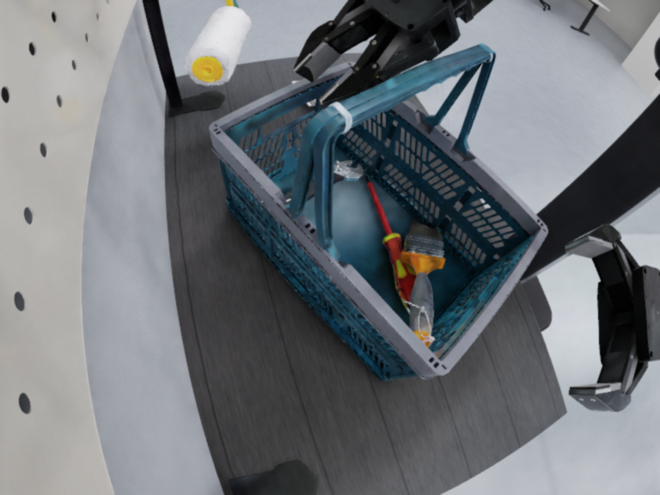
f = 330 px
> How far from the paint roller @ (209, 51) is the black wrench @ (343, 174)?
about 261 mm
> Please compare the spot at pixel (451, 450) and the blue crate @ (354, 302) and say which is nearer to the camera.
the blue crate @ (354, 302)
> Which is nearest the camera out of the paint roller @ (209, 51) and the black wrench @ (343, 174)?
the paint roller
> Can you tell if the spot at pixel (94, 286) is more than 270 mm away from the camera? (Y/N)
N
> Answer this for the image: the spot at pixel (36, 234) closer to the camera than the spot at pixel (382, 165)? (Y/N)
Y
